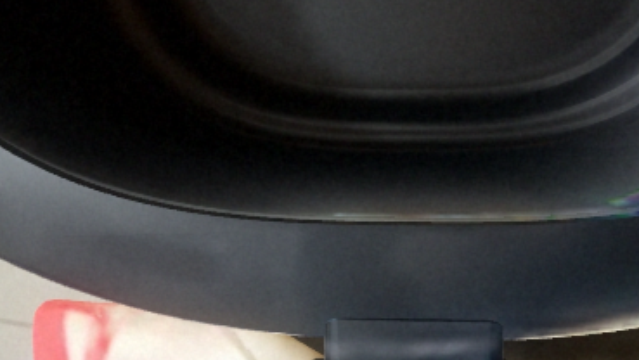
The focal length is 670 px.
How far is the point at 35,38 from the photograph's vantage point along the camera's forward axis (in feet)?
0.452

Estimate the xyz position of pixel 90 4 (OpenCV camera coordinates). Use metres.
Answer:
(-0.054, -0.041, 0.169)

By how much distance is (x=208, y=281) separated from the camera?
10.1cm

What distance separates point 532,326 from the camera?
0.095m

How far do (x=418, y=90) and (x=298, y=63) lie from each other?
1.32 inches

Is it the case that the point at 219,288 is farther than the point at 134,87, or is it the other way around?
the point at 134,87

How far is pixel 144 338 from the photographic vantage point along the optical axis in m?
0.194

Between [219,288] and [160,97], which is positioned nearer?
[219,288]

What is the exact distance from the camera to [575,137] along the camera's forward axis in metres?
0.157

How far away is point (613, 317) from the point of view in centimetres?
9.3

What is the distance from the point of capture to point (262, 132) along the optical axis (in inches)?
6.77

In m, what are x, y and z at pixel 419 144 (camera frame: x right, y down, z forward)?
(0.025, -0.009, 0.167)

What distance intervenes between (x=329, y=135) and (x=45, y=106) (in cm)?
7.0

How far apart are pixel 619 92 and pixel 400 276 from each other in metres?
0.096

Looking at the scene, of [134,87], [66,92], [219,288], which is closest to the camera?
[219,288]

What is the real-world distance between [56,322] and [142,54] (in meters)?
0.082

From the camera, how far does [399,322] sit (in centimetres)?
9.7

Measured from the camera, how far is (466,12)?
0.179 metres

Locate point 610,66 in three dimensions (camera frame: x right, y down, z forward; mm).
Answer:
(76, -30, 172)

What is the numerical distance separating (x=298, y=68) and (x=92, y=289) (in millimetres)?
101

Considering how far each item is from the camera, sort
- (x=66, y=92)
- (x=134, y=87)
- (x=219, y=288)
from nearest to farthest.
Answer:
(x=219, y=288) → (x=66, y=92) → (x=134, y=87)

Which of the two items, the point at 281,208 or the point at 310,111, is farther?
the point at 310,111
